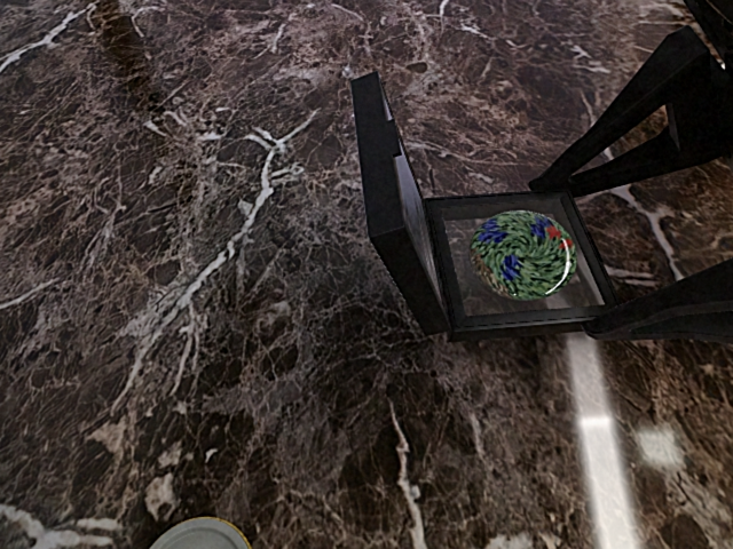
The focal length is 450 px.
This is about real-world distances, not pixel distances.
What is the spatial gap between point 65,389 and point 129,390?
0.096 ft

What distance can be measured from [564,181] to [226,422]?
0.186 meters

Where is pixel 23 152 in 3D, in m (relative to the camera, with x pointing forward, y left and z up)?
(0.298, 0.227, 0.081)

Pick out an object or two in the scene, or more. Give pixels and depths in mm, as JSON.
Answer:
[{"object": "black brooch case", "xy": [407, 249], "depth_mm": 124}]

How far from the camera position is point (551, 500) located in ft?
0.579

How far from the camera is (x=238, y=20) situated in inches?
15.87

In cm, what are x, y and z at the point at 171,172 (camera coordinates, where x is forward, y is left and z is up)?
(28.7, 12.4, 6.5)

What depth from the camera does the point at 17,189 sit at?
0.278 meters

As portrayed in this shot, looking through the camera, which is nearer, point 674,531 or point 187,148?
point 674,531

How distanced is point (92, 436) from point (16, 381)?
50 millimetres

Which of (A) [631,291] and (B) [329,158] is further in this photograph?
(B) [329,158]

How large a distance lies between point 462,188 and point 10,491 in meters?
0.263

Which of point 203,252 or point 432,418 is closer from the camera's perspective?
point 432,418

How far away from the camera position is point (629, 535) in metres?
0.169

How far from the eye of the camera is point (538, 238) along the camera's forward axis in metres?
0.189

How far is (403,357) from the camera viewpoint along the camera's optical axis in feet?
0.695

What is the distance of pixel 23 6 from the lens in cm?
42.0

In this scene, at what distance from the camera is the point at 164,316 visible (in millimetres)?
225
